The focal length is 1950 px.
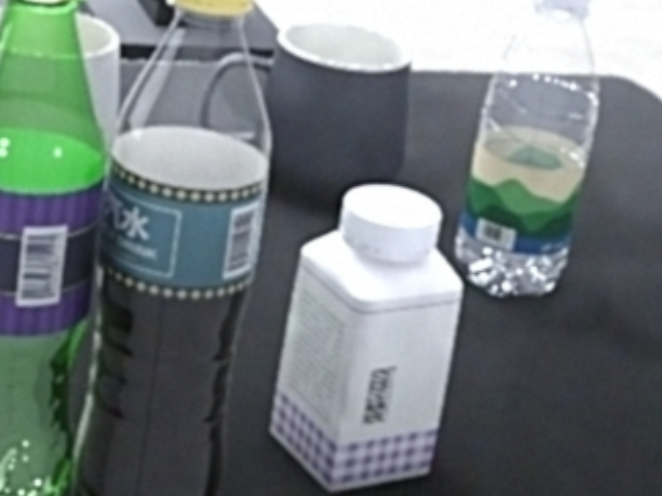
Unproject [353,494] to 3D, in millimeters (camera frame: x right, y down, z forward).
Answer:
(10, 108, 862)

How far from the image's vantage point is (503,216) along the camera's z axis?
3.437 ft

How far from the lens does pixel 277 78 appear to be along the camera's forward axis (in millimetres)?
1133

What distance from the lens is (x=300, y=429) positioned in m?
0.876

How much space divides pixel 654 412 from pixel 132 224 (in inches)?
13.61

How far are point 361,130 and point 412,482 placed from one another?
29.9 centimetres

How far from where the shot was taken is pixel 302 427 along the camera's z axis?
34.42 inches

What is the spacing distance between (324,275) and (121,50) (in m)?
0.597

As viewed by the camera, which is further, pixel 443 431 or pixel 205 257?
pixel 443 431

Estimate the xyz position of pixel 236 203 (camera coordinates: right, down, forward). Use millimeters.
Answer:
(-36, -17, 739)

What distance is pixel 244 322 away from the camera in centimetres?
99.6

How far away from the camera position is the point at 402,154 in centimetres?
115.7

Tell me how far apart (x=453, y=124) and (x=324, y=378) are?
0.483 m

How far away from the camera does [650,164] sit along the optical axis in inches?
50.95

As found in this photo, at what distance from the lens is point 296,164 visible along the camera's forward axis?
1.132 metres

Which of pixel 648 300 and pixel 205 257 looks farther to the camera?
pixel 648 300
